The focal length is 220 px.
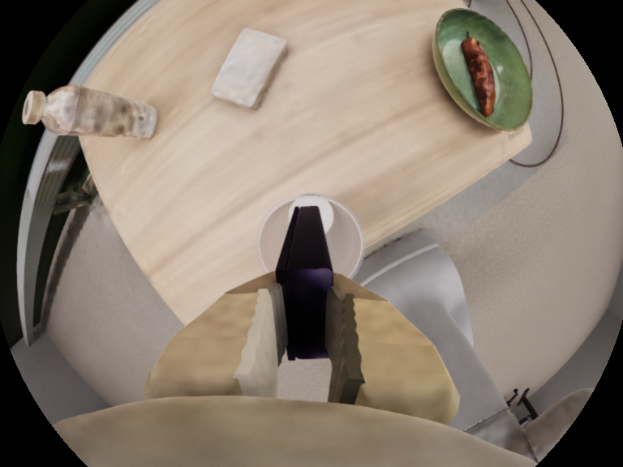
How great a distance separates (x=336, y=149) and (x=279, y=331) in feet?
0.819

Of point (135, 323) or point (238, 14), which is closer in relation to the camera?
point (238, 14)

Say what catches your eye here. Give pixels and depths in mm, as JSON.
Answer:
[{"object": "dark red chili pepper", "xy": [476, 64], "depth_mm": 194}, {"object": "bottle", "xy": [105, 109], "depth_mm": 150}, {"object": "white rectangular block", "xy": [246, 79], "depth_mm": 229}]

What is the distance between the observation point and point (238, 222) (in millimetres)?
310

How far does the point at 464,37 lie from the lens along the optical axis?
197mm

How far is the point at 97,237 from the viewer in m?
0.798

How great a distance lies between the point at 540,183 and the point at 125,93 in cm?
159.6

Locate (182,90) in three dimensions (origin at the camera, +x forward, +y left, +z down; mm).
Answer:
(247, 193, -215)

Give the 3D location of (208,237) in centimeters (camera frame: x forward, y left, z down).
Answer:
(31.7, 15.7, 0.6)

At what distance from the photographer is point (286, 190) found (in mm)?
296

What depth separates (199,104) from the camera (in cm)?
25.6

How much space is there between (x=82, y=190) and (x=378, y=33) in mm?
1243

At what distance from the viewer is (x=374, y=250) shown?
0.806 m

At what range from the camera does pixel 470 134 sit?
265 mm

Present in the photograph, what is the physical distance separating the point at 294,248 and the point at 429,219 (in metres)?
0.804

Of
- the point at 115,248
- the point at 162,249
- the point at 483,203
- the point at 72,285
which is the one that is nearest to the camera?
the point at 162,249

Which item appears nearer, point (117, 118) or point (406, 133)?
point (117, 118)

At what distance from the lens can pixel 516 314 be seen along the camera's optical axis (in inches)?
37.33
